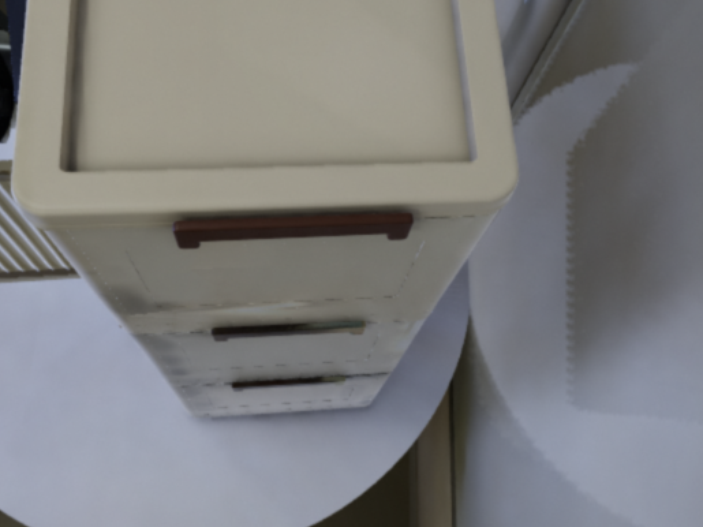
Question: Find the distance between the storage cabinet seen at (232, 355) and the point at (295, 96). Answer in a sentence.
Answer: The estimated distance from the point at (295, 96) to the storage cabinet seen at (232, 355) is 40.6 centimetres.

Question: Find the distance between the point at (79, 303) and the point at (19, 387). Answer in a sentence.
Answer: The estimated distance from the point at (19, 387) to the point at (79, 303) is 14.8 centimetres.

Question: Find the distance between the point at (511, 500) and the point at (614, 504). Answer in a sentence.
Answer: The estimated distance from the point at (614, 504) to the point at (511, 500) is 33.6 centimetres.

